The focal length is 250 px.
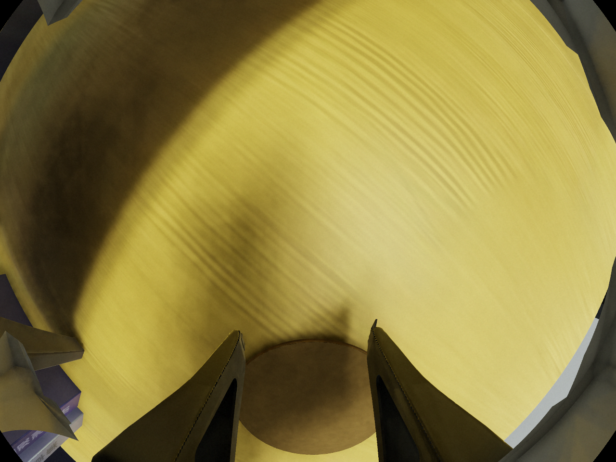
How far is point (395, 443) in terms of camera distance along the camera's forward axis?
0.217 feet

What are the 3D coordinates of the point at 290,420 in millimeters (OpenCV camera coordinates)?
(-11, 117, 125)

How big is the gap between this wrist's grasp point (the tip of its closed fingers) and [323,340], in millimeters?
30

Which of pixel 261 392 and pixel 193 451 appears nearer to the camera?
pixel 193 451

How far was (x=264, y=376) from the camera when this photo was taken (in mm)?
124

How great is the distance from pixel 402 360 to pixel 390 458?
42 millimetres

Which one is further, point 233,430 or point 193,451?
point 233,430

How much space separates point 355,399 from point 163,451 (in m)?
0.120

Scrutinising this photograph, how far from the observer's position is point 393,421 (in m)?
0.072

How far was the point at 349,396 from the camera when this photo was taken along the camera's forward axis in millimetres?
124

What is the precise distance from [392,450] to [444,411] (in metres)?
0.039

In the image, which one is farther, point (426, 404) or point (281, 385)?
point (281, 385)

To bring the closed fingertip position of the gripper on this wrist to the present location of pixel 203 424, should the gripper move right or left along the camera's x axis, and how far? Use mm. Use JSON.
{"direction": "left", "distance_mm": 27}

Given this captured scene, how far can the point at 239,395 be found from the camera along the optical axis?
0.269 feet

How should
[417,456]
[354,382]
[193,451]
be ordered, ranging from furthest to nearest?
1. [354,382]
2. [417,456]
3. [193,451]

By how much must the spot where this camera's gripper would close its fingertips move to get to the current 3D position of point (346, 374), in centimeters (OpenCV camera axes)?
(2.2, 3.5, 2.6)

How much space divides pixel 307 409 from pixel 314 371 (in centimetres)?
3.0

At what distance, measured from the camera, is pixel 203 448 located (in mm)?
64

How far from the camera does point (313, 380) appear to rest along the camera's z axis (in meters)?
0.123

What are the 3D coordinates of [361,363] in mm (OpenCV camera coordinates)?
(29, 72, 123)

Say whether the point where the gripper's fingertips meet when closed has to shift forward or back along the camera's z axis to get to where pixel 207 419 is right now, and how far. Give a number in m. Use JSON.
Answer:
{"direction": "back", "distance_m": 0.045}

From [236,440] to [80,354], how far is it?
0.540 ft

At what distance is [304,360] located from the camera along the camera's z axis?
123 mm

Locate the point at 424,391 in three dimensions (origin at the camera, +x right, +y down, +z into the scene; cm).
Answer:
(3.2, 4.4, 5.5)

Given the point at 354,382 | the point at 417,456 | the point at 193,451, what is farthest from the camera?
the point at 354,382

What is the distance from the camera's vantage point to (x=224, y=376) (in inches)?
2.70

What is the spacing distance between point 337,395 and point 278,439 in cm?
5.6
